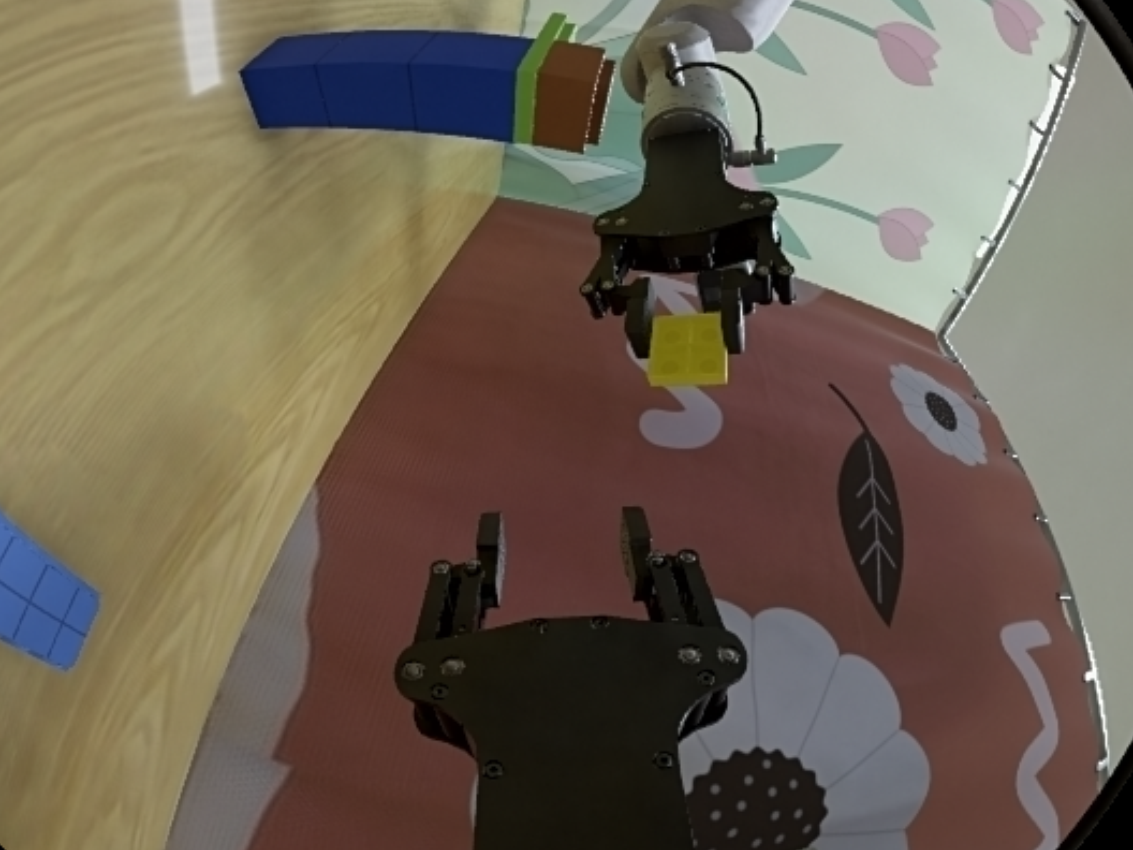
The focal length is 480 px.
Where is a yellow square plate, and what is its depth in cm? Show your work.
Pixel: (681, 346)
Edges: (650, 348), (727, 348)
Span in pixels = 727 - 650 = 77 px
True span ~ 3.2 cm
Depth = focal length * true span / span in pixels = 480 * 3.2 / 77 = 19.9 cm
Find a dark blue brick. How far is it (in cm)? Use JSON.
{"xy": [449, 101], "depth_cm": 14.3}
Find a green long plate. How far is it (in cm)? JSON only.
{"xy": [524, 78], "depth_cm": 13.0}
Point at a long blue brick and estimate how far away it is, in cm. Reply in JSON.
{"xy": [52, 597], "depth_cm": 7.7}
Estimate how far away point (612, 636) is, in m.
0.114
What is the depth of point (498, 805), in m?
0.073
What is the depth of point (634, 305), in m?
0.189
